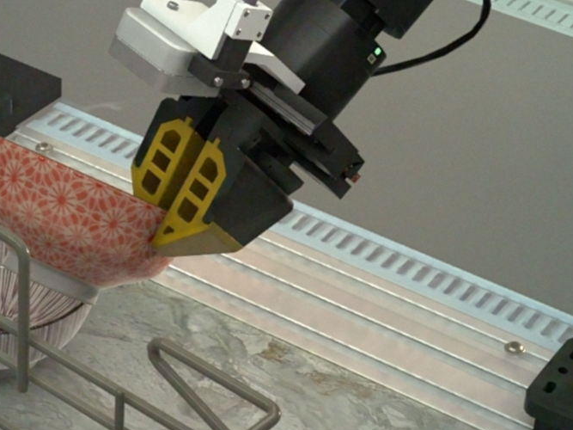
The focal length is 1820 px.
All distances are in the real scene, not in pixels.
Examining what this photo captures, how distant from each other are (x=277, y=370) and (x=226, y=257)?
11.3 cm

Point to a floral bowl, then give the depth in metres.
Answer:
(82, 220), 0.850 metres

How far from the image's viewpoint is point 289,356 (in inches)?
41.29

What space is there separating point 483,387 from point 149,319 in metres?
0.20

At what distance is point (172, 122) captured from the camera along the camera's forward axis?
86.1cm

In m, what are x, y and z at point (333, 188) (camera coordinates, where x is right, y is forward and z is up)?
(0.023, 0.870, 0.013)

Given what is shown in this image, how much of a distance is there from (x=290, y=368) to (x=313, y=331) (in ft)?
0.13

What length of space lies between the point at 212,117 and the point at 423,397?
0.827ft

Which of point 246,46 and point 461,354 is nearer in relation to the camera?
point 246,46

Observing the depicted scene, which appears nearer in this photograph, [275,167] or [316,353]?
[275,167]

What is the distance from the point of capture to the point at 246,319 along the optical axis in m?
1.07

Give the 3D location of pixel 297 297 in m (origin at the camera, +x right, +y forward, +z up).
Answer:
(0.007, 1.096, -0.050)

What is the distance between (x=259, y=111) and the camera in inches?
32.92

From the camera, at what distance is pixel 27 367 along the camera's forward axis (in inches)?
31.58

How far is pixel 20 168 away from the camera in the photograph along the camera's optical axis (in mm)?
854

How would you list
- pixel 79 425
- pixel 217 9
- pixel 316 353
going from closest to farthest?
pixel 217 9
pixel 79 425
pixel 316 353

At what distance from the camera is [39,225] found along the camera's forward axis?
0.85 m

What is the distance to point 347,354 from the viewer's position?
106.7 centimetres
